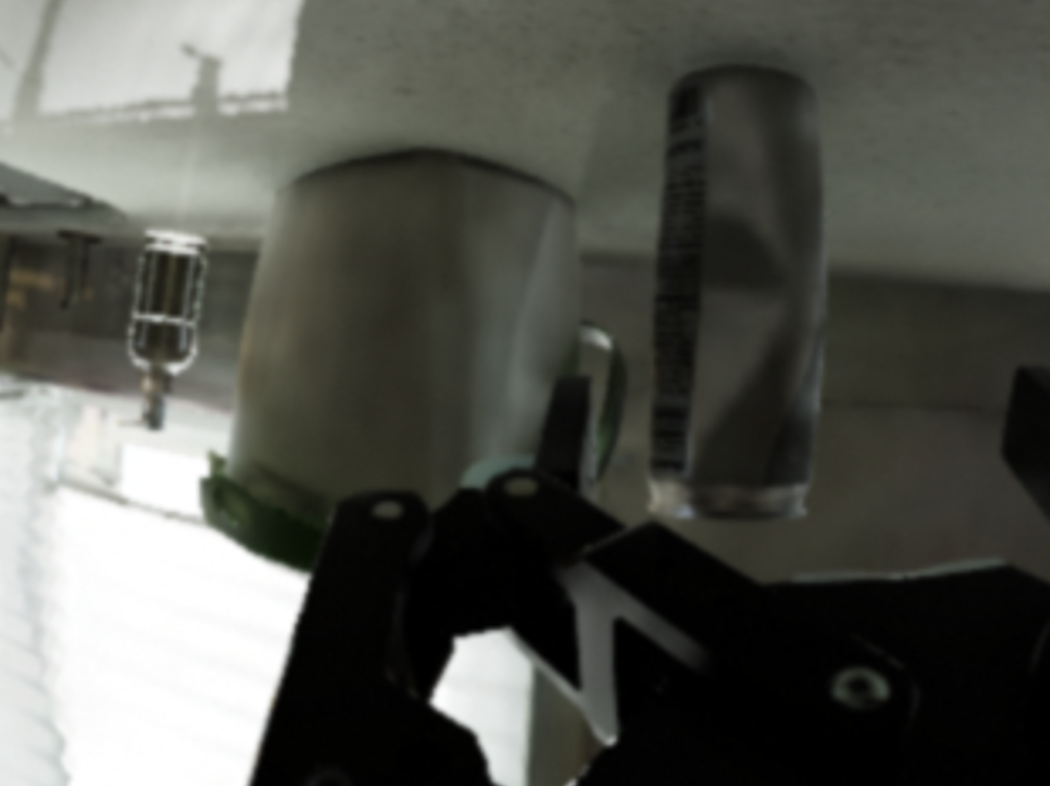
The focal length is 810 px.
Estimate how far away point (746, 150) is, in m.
0.265
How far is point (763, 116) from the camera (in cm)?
26.5
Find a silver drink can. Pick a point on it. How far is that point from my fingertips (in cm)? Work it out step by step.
Where the fingertips would meet: at (800, 388), depth ~ 16.9 cm
Silver drink can: at (706, 279), depth ~ 26.7 cm
Ahead = object depth - fingertip depth = 26.7 - 16.9 = 9.8 cm
Right of the fingertips ~ -1.2 cm
Down from the fingertips ~ -2.5 cm
Distance = sqrt(ahead**2 + right**2 + down**2) = sqrt(9.8**2 + (-1.2)**2 + (-2.5)**2) = 10.2 cm
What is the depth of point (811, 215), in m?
0.264
